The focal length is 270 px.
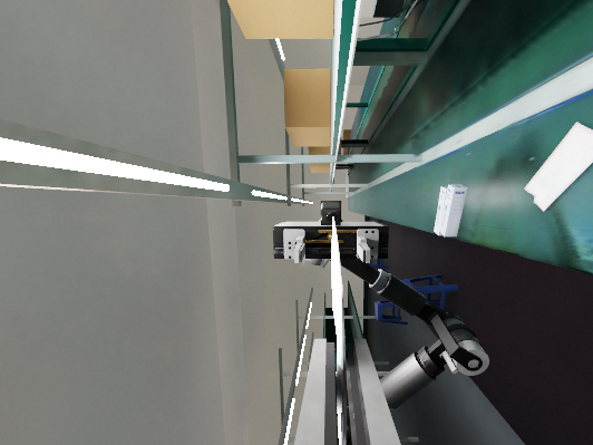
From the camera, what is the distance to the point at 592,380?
0.957 meters

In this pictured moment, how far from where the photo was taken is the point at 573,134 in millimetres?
448

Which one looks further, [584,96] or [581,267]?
[584,96]

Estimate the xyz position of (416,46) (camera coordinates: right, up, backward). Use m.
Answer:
(0.576, 0.776, -1.249)

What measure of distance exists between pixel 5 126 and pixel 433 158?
1.231m

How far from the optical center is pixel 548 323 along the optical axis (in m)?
1.216

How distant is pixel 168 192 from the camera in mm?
748

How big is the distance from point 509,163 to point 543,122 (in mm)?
119

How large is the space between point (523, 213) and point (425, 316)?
1.106ft

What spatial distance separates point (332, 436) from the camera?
5.3cm

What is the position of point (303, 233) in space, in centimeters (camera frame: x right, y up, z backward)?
(1.8, -2.0, -34.0)

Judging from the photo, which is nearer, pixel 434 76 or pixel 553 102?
pixel 553 102

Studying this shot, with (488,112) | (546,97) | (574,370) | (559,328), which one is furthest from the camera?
(559,328)

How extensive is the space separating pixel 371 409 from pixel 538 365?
6.522 feet

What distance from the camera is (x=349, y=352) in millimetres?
81

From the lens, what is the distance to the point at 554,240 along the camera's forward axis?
0.472 metres

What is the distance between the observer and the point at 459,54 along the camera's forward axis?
937mm

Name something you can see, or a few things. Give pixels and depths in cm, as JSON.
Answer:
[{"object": "long white carton", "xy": [457, 199], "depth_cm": 84.2}]
